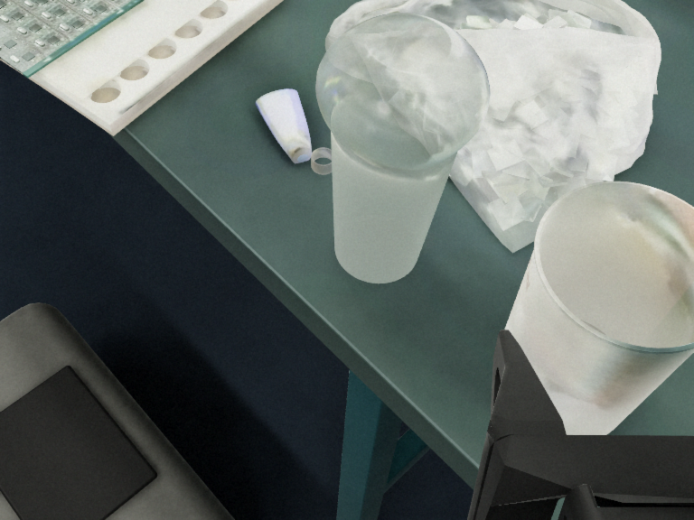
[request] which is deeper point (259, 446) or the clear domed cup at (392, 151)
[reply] point (259, 446)
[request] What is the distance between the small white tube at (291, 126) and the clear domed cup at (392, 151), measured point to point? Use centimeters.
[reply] 18.0 centimetres
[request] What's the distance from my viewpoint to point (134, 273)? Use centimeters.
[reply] Roughly 132.3 centimetres from the viewpoint.
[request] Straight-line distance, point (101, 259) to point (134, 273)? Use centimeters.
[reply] I get 6.7 centimetres.
